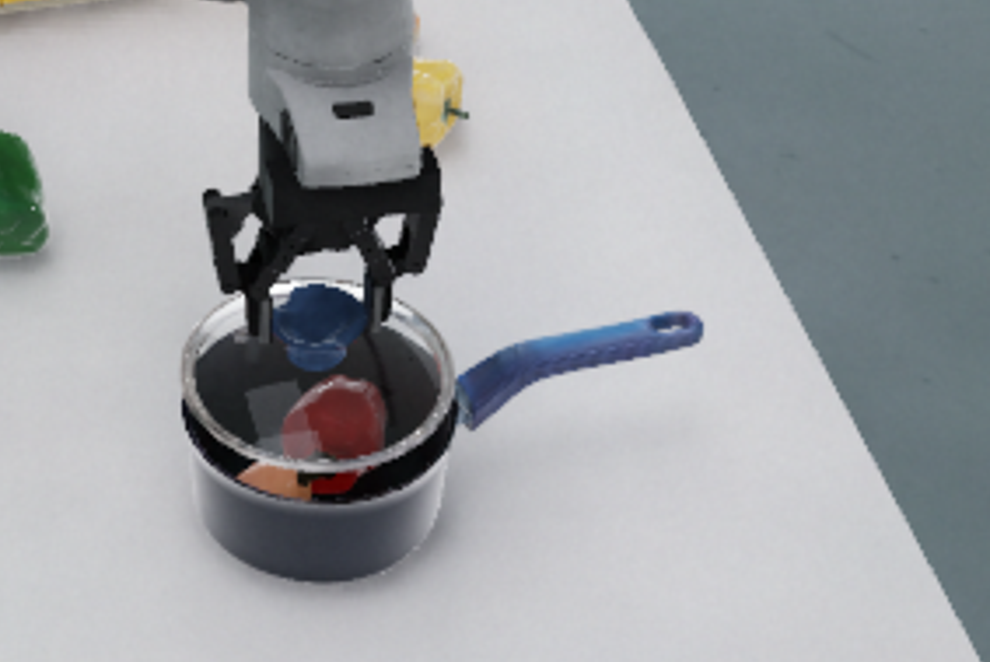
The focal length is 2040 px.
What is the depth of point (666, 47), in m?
3.01
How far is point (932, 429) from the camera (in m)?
2.50
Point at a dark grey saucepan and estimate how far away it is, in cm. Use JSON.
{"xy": [397, 502], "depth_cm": 124.4}
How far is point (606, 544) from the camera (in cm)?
132.3
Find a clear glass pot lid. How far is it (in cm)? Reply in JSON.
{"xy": [313, 376], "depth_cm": 124.0}
